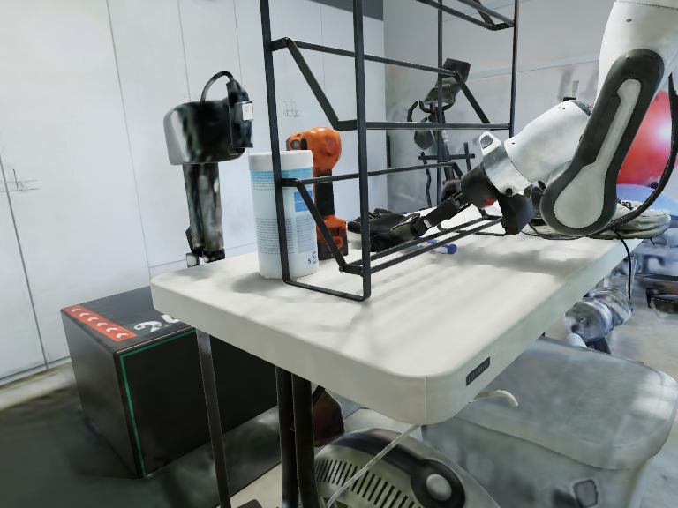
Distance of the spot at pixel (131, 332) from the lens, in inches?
Estimated at 60 inches.
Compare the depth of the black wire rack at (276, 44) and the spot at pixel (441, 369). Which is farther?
The black wire rack at (276, 44) sits farther back.
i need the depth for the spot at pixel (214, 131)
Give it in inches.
Somewhere near 33 inches.
